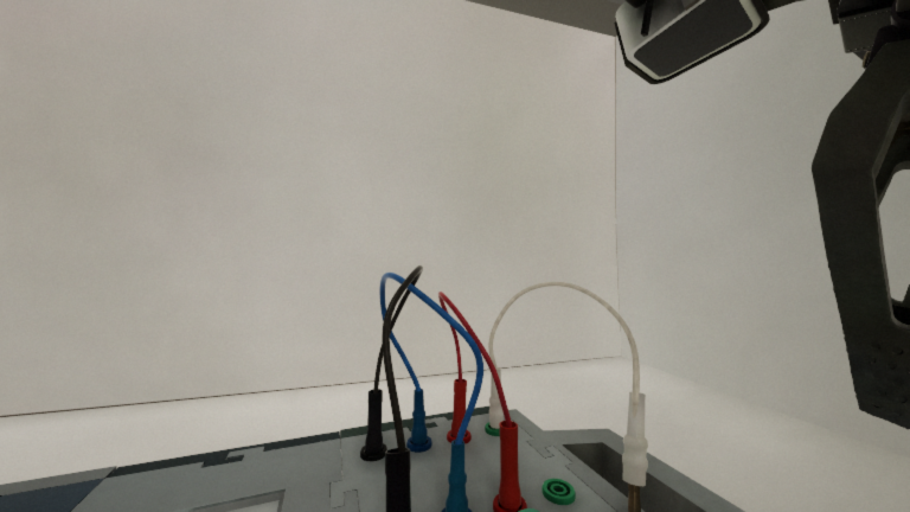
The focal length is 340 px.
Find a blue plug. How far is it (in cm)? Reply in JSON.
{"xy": [416, 429], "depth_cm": 17.5}
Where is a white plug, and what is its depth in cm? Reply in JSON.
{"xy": [629, 456], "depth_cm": 12.6}
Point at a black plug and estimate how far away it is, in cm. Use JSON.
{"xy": [398, 497], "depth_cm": 9.1}
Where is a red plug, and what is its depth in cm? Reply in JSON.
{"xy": [511, 478], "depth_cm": 12.9}
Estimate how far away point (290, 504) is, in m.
0.13
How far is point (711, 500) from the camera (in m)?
0.14
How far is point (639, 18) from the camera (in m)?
0.14
